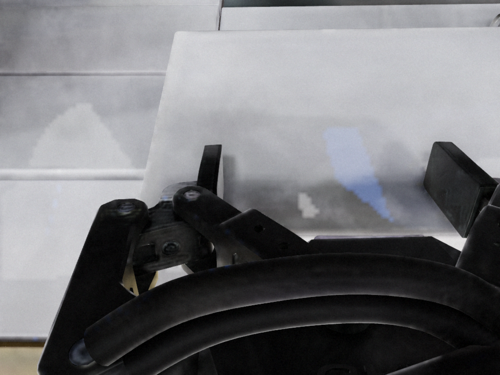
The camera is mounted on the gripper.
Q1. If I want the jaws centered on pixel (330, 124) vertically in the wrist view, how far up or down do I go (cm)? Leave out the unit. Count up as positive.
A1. +0.4

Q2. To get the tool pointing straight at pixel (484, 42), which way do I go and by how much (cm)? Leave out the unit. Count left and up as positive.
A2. (-10.5, +3.1)

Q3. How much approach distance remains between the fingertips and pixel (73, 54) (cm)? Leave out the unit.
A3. 32.4

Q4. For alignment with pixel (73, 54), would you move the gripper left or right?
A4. left

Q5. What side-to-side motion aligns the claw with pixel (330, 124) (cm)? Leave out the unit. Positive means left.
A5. -0.8

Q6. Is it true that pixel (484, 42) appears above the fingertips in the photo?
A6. yes

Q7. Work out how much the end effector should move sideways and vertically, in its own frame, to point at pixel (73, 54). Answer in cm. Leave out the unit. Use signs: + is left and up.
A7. (+23.5, -2.7)

